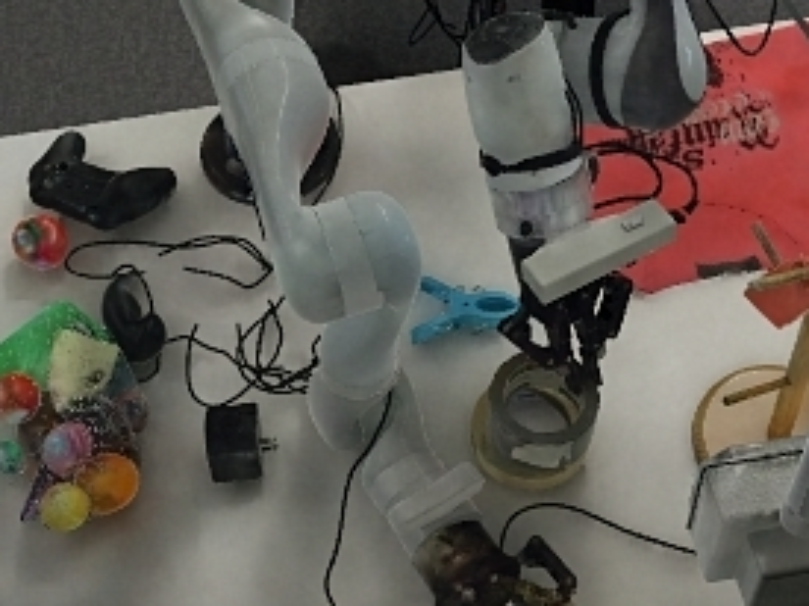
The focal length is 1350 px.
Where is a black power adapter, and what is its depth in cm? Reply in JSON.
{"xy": [242, 436], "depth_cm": 128.1}
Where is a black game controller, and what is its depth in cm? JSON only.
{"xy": [86, 204], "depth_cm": 146.8}
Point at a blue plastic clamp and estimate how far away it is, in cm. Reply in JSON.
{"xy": [469, 304], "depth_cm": 140.2}
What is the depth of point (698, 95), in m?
1.145
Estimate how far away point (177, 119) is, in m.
1.601
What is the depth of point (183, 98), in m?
2.611
